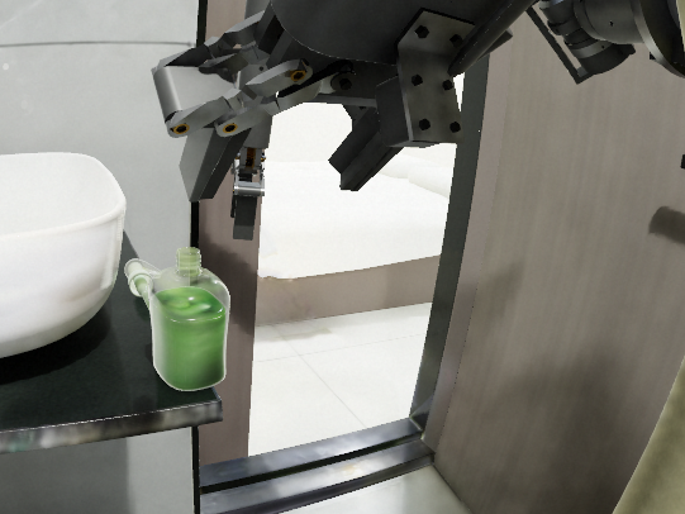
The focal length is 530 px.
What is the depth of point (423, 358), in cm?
142.3
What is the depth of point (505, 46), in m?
1.01
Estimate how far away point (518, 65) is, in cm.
99.0
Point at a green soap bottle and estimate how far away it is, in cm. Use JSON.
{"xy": [198, 358], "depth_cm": 39.6}
